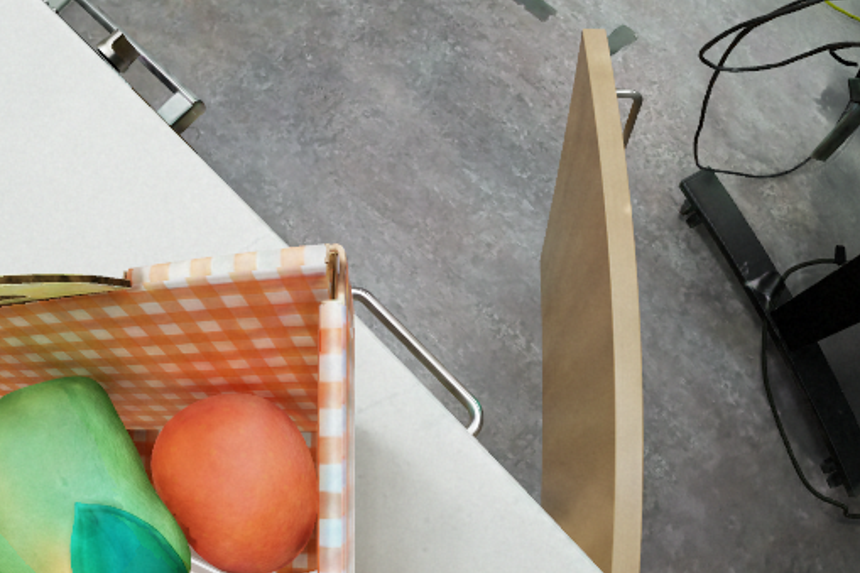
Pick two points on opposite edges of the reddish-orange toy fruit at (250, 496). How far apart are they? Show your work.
Physical span ≈ 5.4 cm
Edge pixels: (191, 403), (290, 560)
Span in pixels = √((290 - 191)² + (560 - 403)²) = 186 px
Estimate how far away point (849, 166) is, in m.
1.000
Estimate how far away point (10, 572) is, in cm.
15.3
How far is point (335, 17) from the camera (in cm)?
127.2
